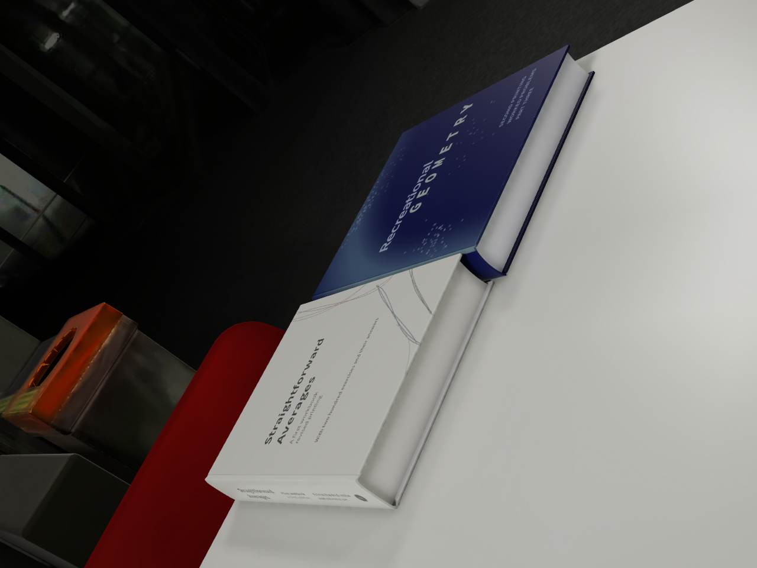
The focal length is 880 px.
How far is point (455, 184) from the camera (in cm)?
71.3
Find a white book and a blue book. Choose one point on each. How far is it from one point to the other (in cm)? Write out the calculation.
White book: pixel (385, 346), depth ~ 62.6 cm
Blue book: pixel (465, 195), depth ~ 68.5 cm
Gap across the image ~ 12.9 cm
Depth gap = 68.5 - 62.6 = 5.9 cm
Straight-line distance = sqrt(gap across the image**2 + depth gap**2) = sqrt(12.9**2 + 5.9**2) = 14.2 cm
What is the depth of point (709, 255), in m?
0.477
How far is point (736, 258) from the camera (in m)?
0.459
